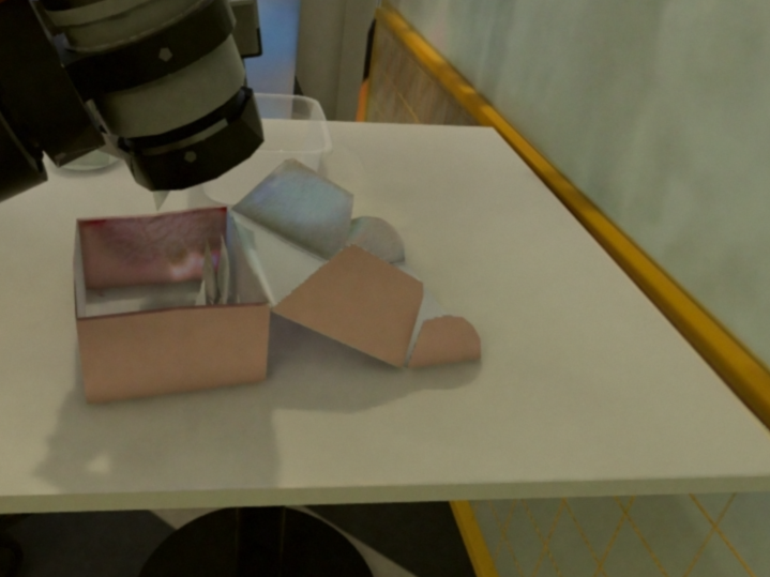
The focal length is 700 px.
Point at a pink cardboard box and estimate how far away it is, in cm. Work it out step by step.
Location: (321, 249)
Endpoints: (74, 294), (404, 257)
Size in the image = sqrt((404 - 74)**2 + (294 - 257)**2) = 332 px
Real size ~ 35.0 cm
Distance = focal length * real size / size in the image = 700 * 35.0 / 332 = 73.8 cm
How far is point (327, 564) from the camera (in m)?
1.305
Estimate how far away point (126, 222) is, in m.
0.666
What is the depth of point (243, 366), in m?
0.579
